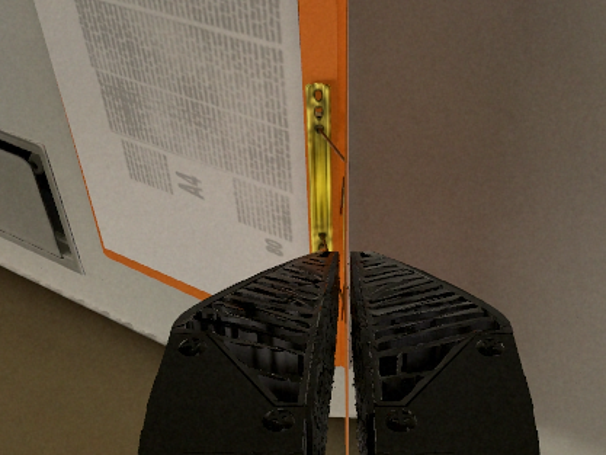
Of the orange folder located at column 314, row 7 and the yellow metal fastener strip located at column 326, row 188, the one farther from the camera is the yellow metal fastener strip.
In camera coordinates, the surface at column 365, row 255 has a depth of 176mm.
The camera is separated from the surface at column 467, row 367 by 125mm.
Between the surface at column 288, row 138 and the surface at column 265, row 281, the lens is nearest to the surface at column 265, row 281.
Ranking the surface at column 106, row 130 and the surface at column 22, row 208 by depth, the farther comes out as the surface at column 22, row 208.
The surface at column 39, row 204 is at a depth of 686mm.
